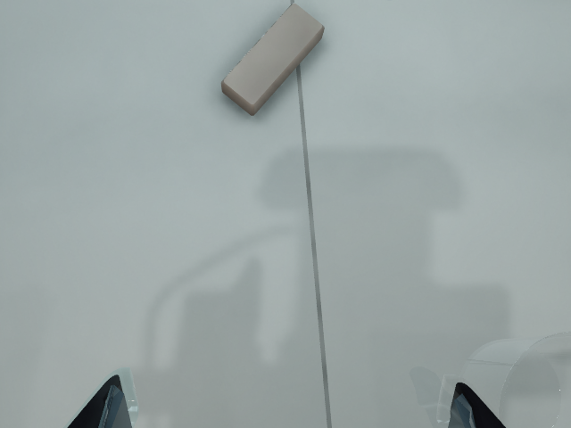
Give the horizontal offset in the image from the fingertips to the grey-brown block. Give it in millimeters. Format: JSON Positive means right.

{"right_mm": -5}

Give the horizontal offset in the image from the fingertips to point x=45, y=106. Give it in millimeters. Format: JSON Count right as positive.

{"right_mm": -104}

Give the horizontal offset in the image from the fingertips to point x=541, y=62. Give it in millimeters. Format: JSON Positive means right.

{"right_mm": 126}

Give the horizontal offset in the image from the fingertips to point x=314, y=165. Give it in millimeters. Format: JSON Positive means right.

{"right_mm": 16}

